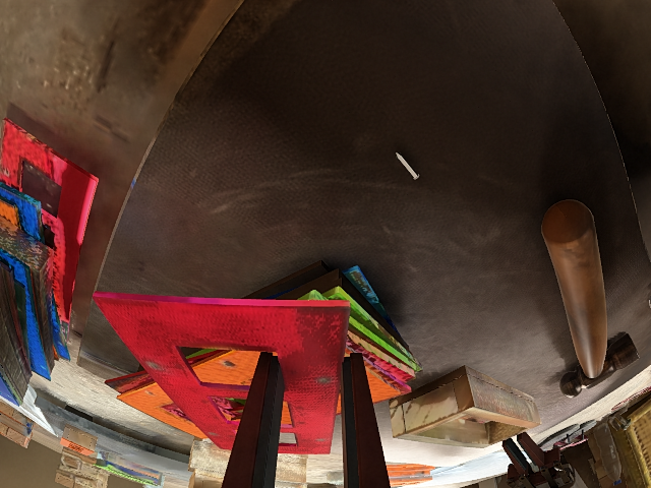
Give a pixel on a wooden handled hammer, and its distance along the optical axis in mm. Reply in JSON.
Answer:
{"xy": [575, 226], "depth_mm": 116}

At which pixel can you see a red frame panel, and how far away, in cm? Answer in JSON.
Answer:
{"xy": [310, 407], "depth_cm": 14.0}

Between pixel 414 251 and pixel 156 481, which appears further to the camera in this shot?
pixel 156 481

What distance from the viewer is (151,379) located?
0.170 m

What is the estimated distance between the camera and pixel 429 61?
9.9 centimetres

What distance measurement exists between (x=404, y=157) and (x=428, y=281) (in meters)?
0.076

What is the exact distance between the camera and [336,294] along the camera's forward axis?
0.130 m

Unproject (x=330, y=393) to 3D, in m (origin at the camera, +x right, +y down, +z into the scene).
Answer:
(0.002, 0.063, 0.129)

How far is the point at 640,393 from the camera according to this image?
0.625 metres

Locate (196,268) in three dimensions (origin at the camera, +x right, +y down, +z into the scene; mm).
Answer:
(-67, 13, 164)

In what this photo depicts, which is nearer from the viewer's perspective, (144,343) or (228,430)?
(144,343)

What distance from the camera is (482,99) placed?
0.349 ft

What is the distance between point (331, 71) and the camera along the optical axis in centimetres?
10.2

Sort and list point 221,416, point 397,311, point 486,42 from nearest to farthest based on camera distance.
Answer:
point 486,42
point 221,416
point 397,311

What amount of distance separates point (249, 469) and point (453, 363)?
0.204m

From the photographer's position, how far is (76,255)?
0.189m

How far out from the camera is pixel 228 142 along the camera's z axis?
0.391ft

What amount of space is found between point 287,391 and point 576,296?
15.7 cm
